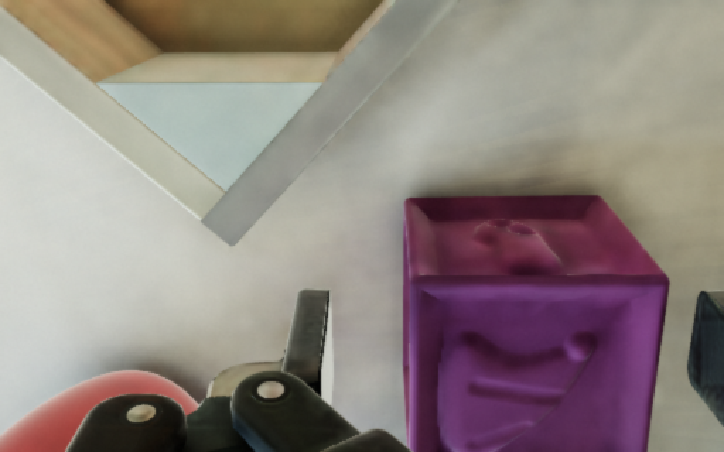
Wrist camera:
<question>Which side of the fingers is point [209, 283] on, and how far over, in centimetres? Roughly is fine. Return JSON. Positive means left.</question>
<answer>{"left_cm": 8}</answer>
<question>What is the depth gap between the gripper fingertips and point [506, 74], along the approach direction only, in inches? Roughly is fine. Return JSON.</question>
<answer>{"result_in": 2}</answer>
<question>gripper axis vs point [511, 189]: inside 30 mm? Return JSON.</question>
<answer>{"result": true}</answer>
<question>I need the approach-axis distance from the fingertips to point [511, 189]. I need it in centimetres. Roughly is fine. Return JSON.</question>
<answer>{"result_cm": 4}</answer>
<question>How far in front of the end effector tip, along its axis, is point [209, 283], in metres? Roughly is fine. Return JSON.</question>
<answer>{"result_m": 0.04}</answer>
